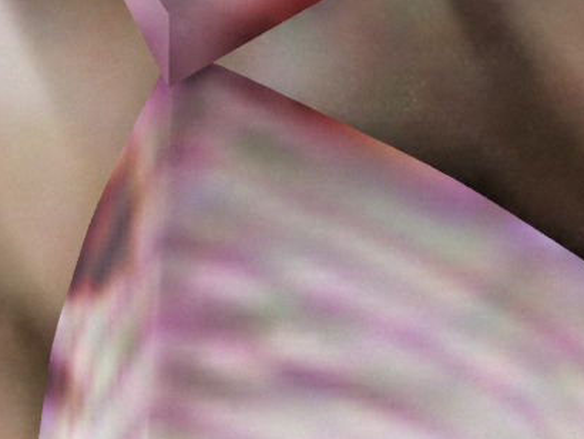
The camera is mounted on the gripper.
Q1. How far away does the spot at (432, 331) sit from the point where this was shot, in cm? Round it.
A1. It's about 9 cm away.

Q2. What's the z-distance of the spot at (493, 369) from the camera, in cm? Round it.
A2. 9 cm from the camera.

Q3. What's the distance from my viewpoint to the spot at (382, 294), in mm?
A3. Estimated at 89 mm.

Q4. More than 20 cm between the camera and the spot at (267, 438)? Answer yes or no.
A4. No.

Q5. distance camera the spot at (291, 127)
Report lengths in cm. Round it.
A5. 9 cm or so.

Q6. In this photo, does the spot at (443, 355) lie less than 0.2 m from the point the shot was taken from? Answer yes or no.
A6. Yes.

